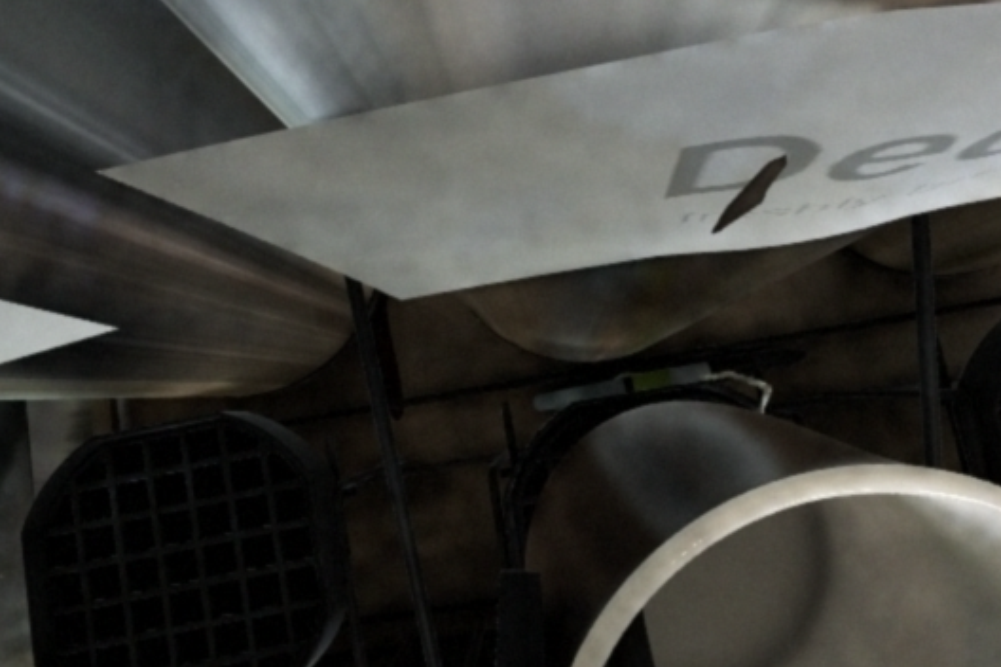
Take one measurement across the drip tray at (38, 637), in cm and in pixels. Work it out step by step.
Real size ≈ 10.8 cm
Edge pixels: (28, 602), (337, 544)
Size in the image = √((337 − 28)² + (602 − 544)²) = 314 px
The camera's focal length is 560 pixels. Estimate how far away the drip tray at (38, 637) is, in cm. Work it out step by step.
Depth = focal length × real size ÷ size in the image = 560 × 10.8 ÷ 314 = 19.3 cm
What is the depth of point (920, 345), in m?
0.168
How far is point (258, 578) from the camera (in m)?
0.207
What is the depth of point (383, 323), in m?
0.307
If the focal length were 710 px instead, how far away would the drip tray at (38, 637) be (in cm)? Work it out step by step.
Depth = focal length × real size ÷ size in the image = 710 × 10.8 ÷ 314 = 24.4 cm
